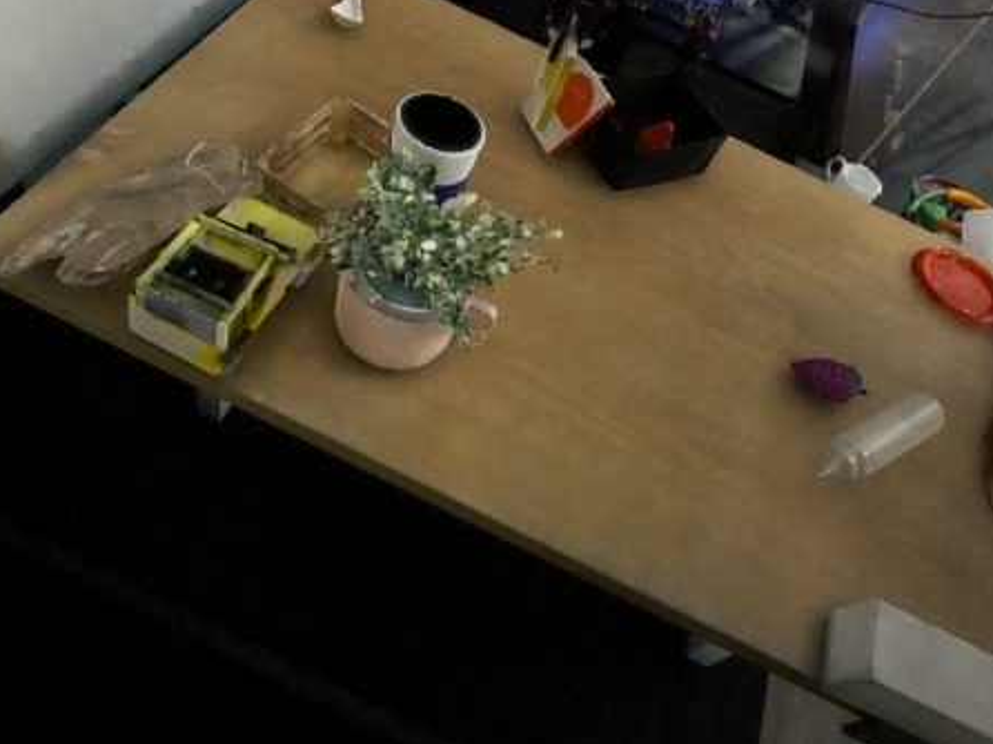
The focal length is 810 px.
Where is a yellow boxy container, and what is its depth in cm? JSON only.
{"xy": [212, 330], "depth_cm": 66.8}
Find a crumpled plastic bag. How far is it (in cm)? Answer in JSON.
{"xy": [119, 214], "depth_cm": 74.8}
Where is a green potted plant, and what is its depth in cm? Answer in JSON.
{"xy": [421, 284], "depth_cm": 68.3}
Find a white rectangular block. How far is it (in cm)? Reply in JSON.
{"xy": [918, 684], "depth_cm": 68.4}
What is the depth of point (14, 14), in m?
0.811
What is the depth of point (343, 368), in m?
0.787
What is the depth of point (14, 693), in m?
1.209
